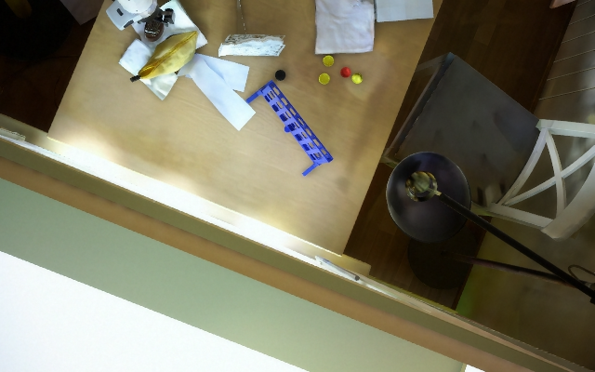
distance from camera to the white napkin holder @ (236, 48) (meters) ... 2.41
nearer the camera, the white chair @ (494, 139) or the napkins @ (269, 41) ... napkins
depth diff the point at (62, 49) - the white paper slips @ (229, 102) (meters) ... 0.65
